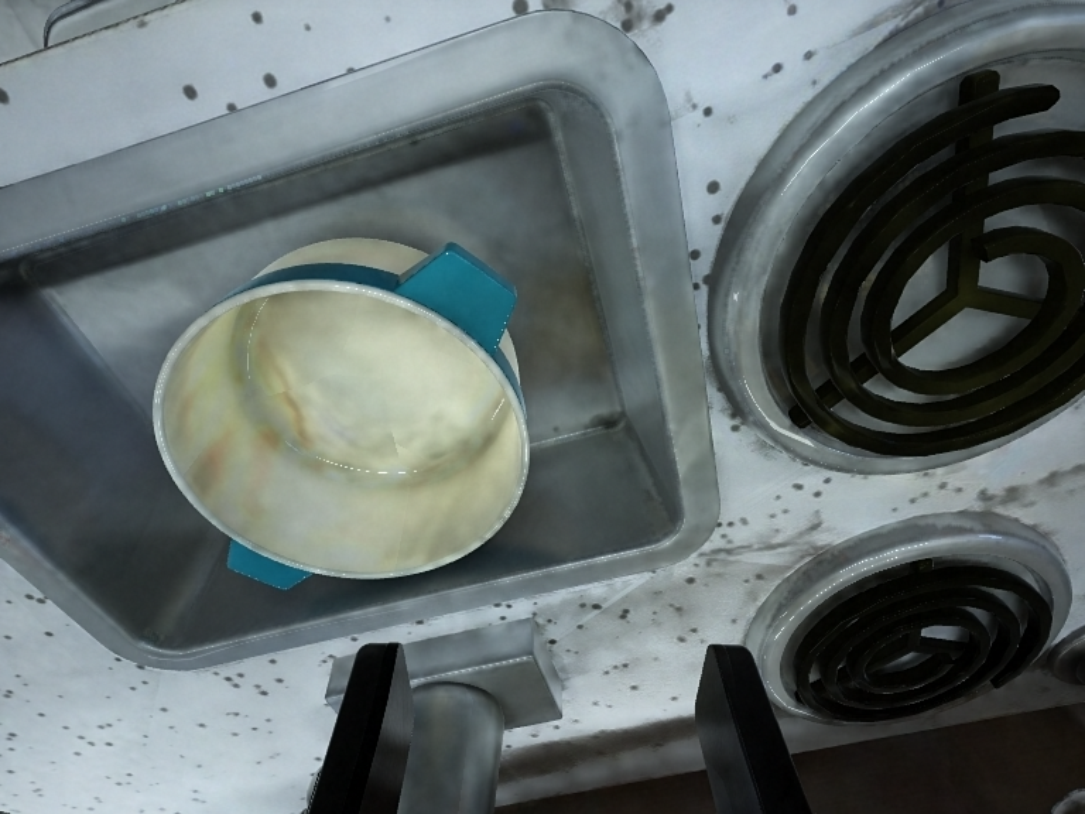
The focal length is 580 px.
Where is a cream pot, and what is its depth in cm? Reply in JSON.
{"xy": [355, 420], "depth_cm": 25.6}
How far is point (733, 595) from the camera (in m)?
0.240
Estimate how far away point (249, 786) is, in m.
0.308
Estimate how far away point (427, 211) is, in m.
0.214
